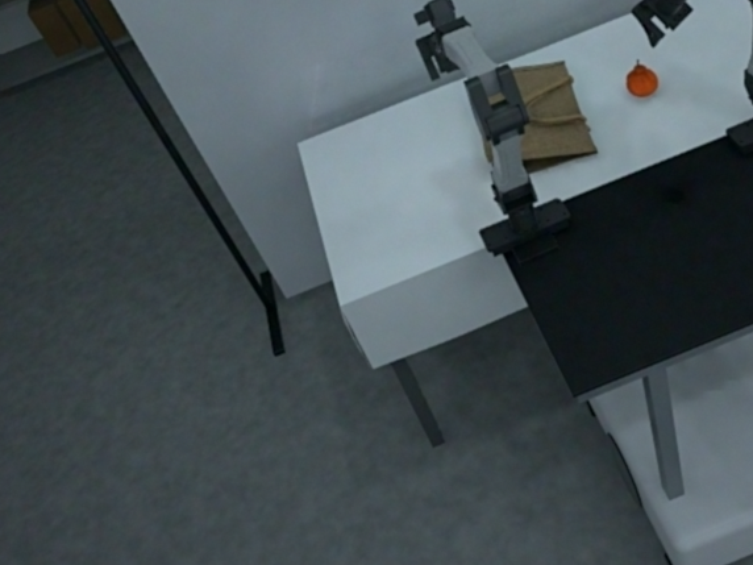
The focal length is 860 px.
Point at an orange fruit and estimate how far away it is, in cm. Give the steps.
Pixel: (636, 80)
Edge pixels: (628, 72), (655, 91)
Span in pixels = sqrt((655 - 628)**2 + (91 - 72)**2) = 33 px
True span ~ 8.6 cm
Depth = focal length * true span / span in pixels = 860 * 8.6 / 33 = 224.1 cm
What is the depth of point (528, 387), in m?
2.599
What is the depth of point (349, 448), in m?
2.614
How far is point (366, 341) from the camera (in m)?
2.133
